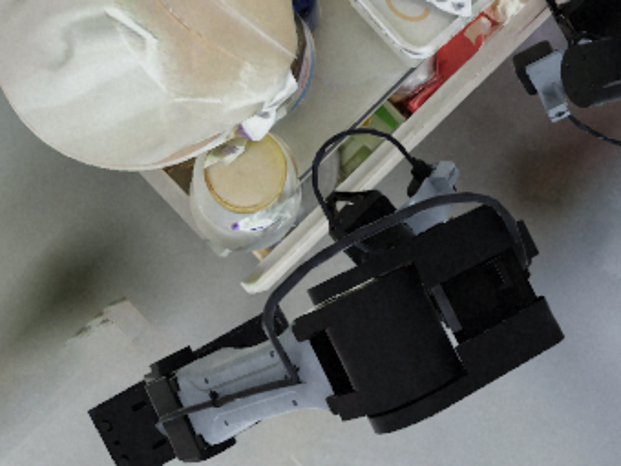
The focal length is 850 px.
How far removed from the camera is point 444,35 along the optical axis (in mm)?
707

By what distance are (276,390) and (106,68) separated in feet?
0.886

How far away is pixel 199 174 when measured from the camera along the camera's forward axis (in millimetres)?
721

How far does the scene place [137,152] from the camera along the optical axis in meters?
0.664

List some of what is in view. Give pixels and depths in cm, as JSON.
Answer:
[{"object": "jar", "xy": [249, 189], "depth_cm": 69.0}]

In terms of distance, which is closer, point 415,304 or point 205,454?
point 415,304

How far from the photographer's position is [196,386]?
63.3 centimetres

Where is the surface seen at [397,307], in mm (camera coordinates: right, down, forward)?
(47, 41, 464)

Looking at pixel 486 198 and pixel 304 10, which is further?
pixel 304 10

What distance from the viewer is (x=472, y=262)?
0.481 metres

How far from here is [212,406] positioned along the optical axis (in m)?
0.607

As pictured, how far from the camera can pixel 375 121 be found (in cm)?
100.3

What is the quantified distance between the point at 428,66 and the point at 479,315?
0.553 m

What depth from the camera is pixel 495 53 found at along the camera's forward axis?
924mm

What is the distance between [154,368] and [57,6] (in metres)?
0.294

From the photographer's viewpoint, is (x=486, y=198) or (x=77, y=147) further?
(x=77, y=147)

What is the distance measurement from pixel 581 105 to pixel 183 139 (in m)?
0.362

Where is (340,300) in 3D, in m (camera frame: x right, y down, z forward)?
(0.017, 0.037, 0.467)
